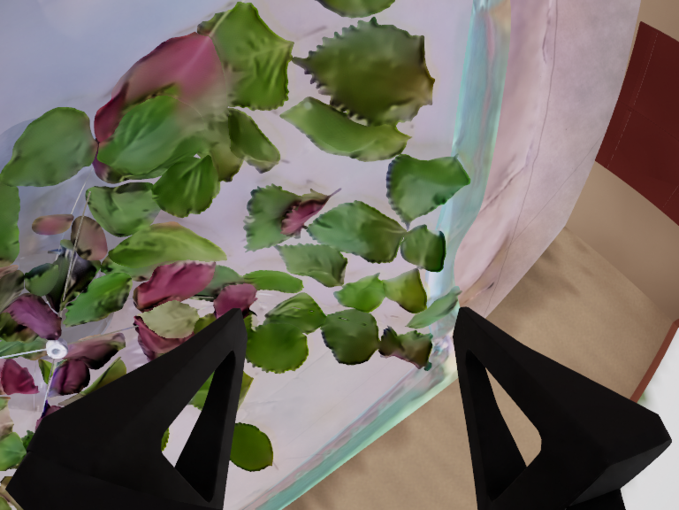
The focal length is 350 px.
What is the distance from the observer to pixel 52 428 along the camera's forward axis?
0.140ft

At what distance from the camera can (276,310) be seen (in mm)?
414

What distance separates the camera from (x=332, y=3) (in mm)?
157

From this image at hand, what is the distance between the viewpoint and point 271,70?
0.616 feet

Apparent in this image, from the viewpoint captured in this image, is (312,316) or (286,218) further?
(312,316)

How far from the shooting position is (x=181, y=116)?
19.6cm

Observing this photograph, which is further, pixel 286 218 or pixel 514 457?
pixel 286 218

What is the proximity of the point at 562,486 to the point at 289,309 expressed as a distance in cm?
38.7

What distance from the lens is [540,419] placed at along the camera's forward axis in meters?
0.058

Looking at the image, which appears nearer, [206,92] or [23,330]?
[206,92]

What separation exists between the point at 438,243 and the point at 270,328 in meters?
0.221

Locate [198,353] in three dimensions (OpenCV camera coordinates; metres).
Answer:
(-0.035, 0.024, 0.080)

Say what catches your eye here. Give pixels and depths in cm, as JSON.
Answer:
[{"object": "dark round leaf", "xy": [346, 348], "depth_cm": 42.9}, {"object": "small dark leaf", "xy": [415, 249], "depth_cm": 32.0}, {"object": "toothed olive leaf", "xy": [384, 75], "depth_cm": 18.7}]

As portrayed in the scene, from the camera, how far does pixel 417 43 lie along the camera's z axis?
166 mm

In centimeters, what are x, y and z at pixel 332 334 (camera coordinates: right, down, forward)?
(-0.8, 10.0, 43.6)

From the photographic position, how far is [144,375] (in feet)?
0.216

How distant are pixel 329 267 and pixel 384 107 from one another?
0.651 ft

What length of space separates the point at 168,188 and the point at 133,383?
225mm
